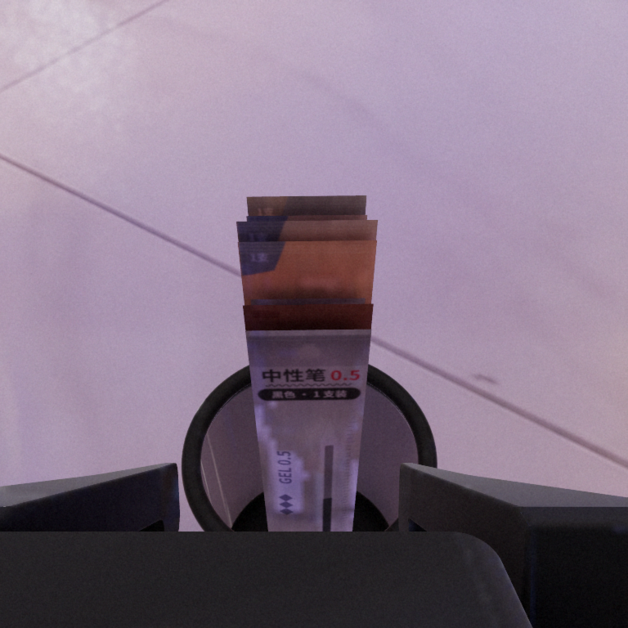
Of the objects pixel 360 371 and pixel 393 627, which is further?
pixel 360 371

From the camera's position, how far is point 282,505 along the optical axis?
23.8 centimetres

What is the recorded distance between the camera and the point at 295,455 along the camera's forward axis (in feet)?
0.697

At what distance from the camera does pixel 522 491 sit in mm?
88

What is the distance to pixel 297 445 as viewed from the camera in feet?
0.684

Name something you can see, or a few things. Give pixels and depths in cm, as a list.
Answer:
- white pen packet (293, 440): 20.7 cm

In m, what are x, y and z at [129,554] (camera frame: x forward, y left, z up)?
(0.066, 0.018, -0.023)

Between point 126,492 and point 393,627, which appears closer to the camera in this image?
point 393,627

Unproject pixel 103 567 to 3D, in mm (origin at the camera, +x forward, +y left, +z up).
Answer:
(65, 20, -24)

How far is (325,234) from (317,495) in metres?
0.098

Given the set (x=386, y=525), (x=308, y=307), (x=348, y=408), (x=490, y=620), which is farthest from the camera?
(x=386, y=525)

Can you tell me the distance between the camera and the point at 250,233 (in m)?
0.177

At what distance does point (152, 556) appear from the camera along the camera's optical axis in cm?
6.6

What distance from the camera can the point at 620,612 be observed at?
7.2 centimetres

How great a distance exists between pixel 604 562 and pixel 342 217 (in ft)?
0.430

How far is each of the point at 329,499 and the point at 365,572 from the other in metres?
0.176

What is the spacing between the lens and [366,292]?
18.9cm

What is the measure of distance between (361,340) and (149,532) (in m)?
0.111
